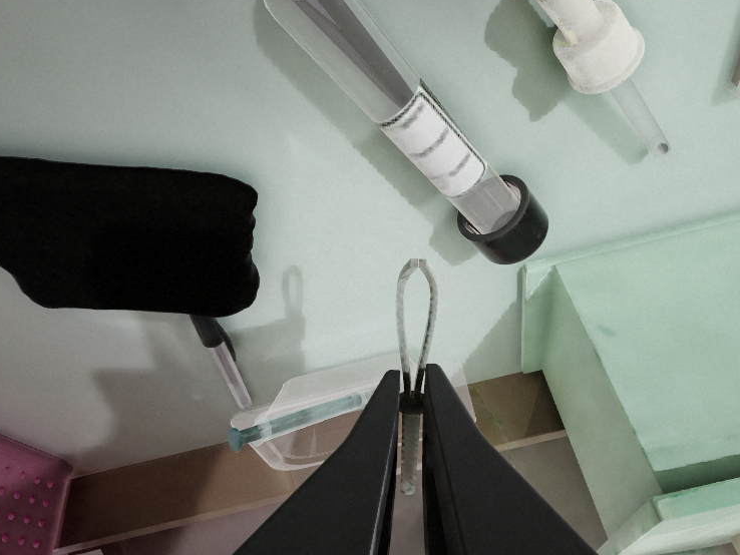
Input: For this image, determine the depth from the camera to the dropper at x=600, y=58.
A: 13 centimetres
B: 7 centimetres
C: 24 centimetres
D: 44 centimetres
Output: A
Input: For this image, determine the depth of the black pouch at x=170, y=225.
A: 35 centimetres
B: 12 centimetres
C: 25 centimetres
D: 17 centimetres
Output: D
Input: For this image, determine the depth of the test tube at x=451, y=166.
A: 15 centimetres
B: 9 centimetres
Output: A
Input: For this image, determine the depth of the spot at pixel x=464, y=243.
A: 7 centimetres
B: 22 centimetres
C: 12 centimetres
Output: B
